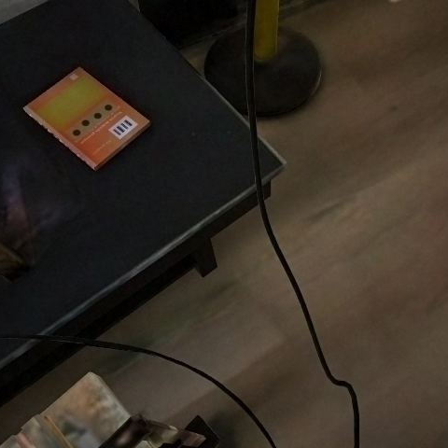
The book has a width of 5in.
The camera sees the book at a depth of 36in.
